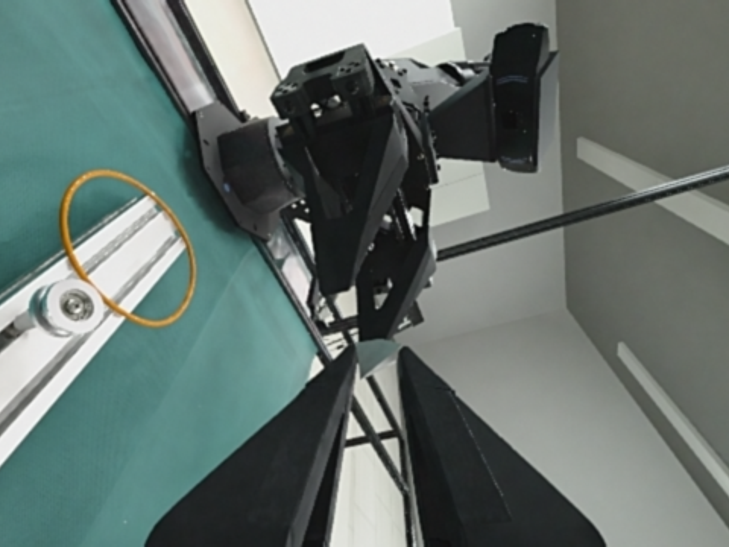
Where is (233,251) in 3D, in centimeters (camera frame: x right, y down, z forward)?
(-18.5, -3.2, 51.1)

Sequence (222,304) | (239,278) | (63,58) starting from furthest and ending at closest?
(239,278) > (222,304) > (63,58)

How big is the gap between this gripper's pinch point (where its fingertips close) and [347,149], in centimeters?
9.7

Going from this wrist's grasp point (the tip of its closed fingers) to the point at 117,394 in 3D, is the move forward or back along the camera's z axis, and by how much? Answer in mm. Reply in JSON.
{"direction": "forward", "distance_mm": 152}

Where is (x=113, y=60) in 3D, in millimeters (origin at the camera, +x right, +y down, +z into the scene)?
(-268, -230, 387)

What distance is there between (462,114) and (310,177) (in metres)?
0.115

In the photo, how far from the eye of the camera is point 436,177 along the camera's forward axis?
0.219 m

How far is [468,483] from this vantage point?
2.74 inches

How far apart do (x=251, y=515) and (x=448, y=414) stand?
5.1 centimetres

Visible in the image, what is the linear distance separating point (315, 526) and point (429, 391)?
46 millimetres

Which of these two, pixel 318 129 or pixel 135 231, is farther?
pixel 135 231

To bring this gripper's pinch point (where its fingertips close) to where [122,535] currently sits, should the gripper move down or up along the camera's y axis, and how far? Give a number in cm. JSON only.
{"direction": "down", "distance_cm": 15.9}

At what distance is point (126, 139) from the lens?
0.375 m

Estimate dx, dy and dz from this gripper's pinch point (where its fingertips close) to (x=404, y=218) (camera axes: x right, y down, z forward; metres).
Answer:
(0.019, -0.063, 0.070)

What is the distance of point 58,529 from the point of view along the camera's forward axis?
0.227 metres

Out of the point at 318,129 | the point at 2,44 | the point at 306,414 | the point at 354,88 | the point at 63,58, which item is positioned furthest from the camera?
the point at 63,58

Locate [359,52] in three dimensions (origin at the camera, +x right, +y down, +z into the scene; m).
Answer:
(-0.002, -0.100, 0.159)

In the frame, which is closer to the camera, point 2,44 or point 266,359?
point 2,44

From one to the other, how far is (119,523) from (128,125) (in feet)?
1.202

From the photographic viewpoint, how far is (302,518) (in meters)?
0.069

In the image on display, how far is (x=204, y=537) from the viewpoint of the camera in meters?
0.061

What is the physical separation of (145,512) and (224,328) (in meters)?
0.199

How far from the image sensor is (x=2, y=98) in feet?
0.878

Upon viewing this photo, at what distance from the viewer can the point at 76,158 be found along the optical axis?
312mm

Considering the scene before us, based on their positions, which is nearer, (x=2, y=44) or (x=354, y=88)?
(x=354, y=88)

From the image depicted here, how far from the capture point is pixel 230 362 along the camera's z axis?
17.10 inches

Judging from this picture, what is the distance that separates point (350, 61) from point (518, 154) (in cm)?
12.9
